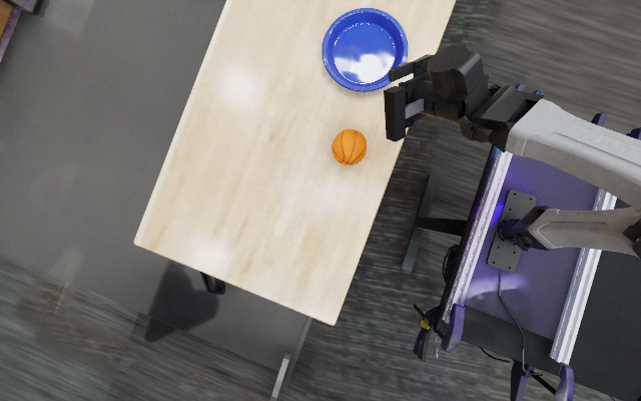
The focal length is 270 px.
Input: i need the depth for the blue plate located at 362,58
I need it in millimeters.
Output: The blue plate located at 362,58 sits about 724 mm away.
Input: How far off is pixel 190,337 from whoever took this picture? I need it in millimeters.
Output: Somewhere near 1732 mm.
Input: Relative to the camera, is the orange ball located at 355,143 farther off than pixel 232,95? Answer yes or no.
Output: No.
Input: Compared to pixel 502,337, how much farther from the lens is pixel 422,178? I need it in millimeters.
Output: It's 995 mm farther away.
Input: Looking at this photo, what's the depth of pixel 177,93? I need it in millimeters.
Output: Pixel 177,93 sits about 1812 mm away.
